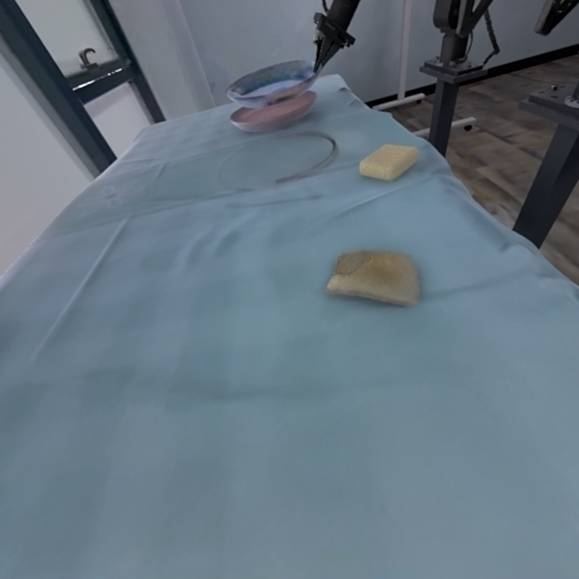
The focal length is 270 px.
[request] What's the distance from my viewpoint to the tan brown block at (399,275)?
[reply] Looks like 26.8 cm.
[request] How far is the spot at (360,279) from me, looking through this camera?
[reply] Close to 26.7 cm.
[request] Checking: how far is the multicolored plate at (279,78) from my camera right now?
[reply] 79.4 cm from the camera.
